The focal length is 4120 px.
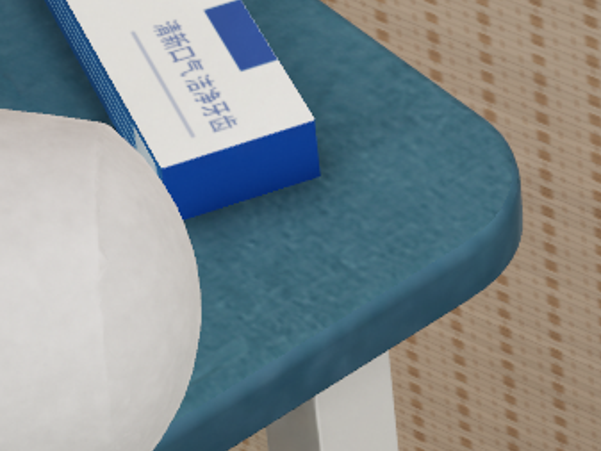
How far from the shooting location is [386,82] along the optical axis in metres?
1.672

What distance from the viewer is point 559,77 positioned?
2.004 meters

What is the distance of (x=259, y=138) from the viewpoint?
63.30 inches

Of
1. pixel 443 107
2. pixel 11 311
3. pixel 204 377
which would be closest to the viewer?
pixel 11 311

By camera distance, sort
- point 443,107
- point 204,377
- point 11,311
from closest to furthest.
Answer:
point 11,311
point 204,377
point 443,107

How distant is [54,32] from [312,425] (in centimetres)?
19.8

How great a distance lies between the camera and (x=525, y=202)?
2.079 meters

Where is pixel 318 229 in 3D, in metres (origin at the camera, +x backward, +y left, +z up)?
(-1.610, -0.007, -0.001)

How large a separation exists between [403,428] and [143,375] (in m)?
1.224

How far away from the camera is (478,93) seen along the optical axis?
2.049 m

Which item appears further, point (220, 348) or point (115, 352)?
point (220, 348)

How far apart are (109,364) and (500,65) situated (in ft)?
3.302

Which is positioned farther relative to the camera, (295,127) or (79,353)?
(295,127)

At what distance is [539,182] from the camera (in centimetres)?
206.2

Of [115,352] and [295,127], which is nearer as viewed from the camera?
[115,352]

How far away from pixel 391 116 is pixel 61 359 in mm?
636

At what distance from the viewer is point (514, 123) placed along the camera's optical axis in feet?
6.713

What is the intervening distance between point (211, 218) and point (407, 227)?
78mm

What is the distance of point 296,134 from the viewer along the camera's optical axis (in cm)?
161.4

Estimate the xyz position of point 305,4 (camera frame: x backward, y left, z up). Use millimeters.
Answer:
(-1714, -2, 92)

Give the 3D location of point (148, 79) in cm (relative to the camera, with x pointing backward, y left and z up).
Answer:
(-163.9, 6.0, 5.8)

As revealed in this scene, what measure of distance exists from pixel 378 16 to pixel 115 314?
103.7cm

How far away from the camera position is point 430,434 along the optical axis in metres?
2.252
